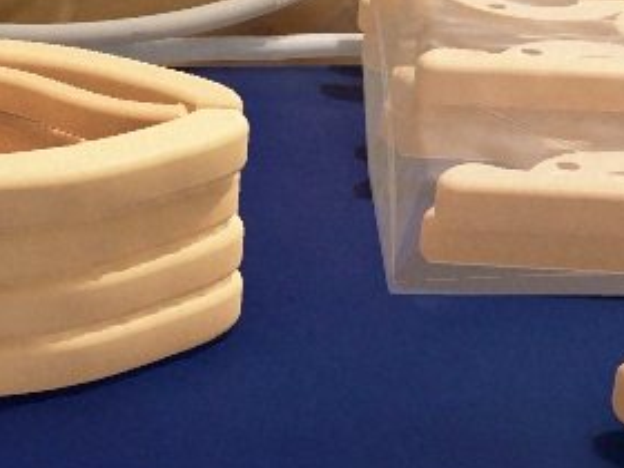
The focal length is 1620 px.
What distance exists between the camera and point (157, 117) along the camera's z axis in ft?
0.857

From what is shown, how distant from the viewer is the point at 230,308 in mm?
265

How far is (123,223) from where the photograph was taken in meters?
0.244

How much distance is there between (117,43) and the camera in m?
0.383

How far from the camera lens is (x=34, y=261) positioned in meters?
0.237

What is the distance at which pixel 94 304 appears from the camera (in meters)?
0.244

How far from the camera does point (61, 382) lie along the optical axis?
245 millimetres
